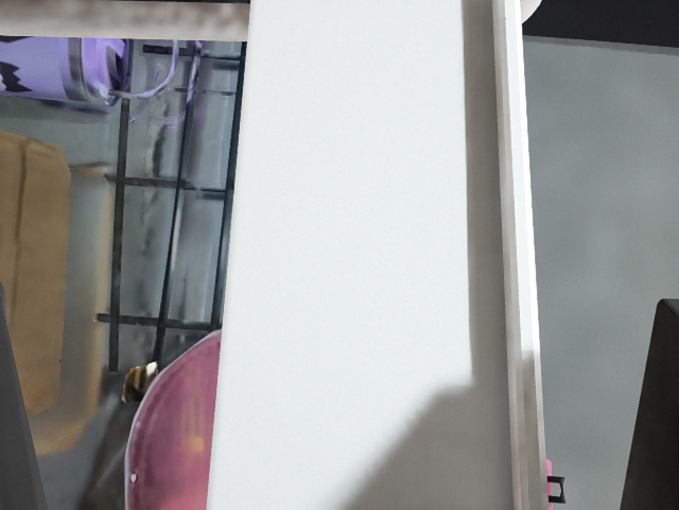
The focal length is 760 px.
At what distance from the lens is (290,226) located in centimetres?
8.9

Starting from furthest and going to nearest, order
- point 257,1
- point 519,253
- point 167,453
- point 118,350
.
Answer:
1. point 118,350
2. point 167,453
3. point 257,1
4. point 519,253

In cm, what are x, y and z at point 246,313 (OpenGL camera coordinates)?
(-1.0, -0.7, -8.6)

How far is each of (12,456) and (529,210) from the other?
56 millimetres

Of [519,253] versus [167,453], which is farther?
[167,453]

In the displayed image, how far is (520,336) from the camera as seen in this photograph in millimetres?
76

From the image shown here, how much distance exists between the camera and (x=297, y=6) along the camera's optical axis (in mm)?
100

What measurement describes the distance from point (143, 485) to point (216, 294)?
17.1 cm

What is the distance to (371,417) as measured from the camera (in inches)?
3.16

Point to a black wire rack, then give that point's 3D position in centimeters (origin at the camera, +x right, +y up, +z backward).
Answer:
(177, 184), at (-14.8, 6.4, -69.5)

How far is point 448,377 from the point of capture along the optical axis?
0.081 meters

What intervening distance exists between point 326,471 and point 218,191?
0.651 meters

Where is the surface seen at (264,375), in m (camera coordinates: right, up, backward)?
(-0.008, -0.013, -0.083)

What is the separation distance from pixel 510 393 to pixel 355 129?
36mm

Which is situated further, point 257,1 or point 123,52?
point 123,52

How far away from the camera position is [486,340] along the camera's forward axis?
8.1 centimetres

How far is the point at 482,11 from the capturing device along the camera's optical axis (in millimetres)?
96

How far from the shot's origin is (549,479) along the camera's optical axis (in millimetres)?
563
